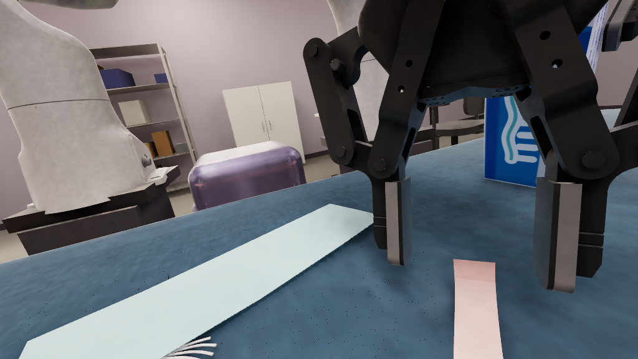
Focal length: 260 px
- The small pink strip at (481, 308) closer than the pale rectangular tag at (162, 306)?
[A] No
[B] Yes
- [B]
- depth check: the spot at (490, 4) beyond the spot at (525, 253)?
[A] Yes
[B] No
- [B]
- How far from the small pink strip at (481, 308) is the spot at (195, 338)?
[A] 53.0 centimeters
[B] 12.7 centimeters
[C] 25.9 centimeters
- [B]
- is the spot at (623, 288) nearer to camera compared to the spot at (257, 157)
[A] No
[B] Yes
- [B]
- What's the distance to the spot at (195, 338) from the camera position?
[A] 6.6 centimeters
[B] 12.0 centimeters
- [B]
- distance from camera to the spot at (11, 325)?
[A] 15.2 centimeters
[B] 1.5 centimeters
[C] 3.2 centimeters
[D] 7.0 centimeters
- [A]
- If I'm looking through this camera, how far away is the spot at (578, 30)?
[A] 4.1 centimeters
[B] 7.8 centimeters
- [B]
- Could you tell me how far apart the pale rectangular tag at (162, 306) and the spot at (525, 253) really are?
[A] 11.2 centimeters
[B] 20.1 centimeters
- [B]
